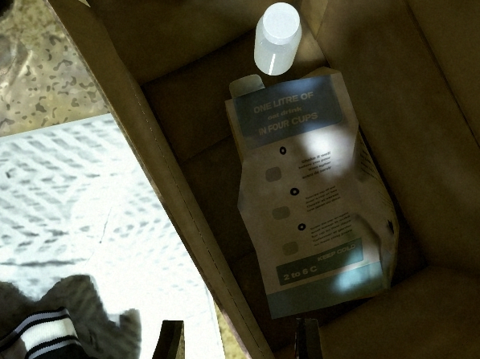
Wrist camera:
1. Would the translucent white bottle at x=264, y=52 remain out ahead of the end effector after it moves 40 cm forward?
no
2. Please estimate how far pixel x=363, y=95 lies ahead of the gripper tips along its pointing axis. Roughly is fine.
29 cm
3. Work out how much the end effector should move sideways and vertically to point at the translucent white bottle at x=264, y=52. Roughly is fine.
right: 2 cm; up: 9 cm
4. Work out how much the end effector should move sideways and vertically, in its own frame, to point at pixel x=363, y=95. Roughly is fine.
right: 9 cm; up: 6 cm
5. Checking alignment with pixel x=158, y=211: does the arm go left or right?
left
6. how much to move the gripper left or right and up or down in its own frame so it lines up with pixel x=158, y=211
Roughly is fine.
left: 7 cm; down: 4 cm
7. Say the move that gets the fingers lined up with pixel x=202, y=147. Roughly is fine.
left: 4 cm; up: 1 cm
